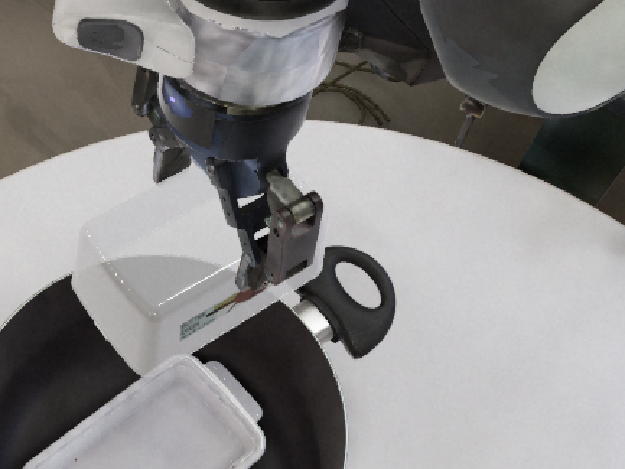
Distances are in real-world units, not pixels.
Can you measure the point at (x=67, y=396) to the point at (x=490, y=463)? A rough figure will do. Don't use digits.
Thirty-two centimetres.
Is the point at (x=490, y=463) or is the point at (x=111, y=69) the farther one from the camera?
The point at (x=111, y=69).
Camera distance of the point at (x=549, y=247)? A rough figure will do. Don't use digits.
Ninety-seven centimetres.
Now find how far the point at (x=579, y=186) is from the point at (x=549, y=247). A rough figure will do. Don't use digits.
Twenty centimetres.
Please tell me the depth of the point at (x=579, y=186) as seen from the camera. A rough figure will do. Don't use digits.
One hundred fifteen centimetres.
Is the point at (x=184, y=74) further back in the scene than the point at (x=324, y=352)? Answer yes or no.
No.
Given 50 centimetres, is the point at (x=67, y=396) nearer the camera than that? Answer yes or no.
No.
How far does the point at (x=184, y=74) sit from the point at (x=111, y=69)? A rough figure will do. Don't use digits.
One hundred forty-two centimetres.
